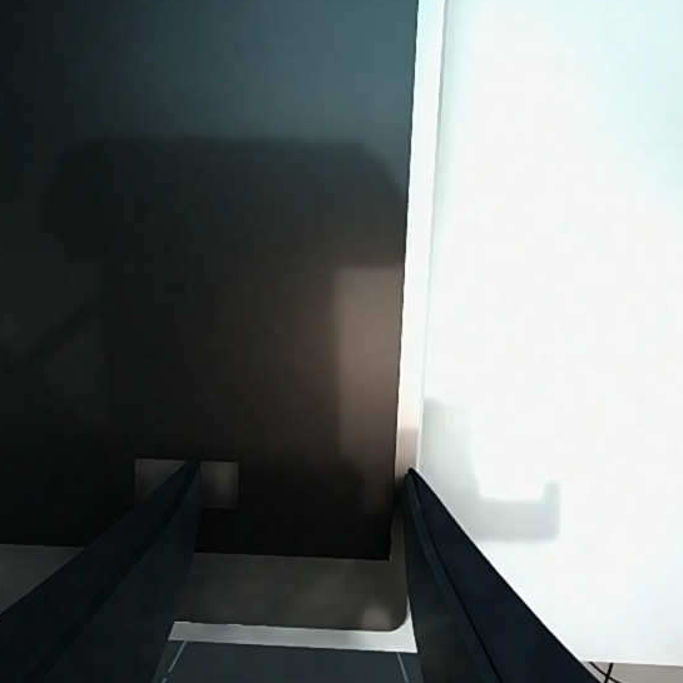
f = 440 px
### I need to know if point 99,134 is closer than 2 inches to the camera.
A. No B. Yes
A.

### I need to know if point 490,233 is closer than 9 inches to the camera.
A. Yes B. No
A.

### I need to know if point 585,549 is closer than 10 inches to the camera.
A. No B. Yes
B.

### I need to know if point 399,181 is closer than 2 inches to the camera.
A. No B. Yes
A.

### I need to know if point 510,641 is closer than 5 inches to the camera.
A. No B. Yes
B.

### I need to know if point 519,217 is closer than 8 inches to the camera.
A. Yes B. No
A.

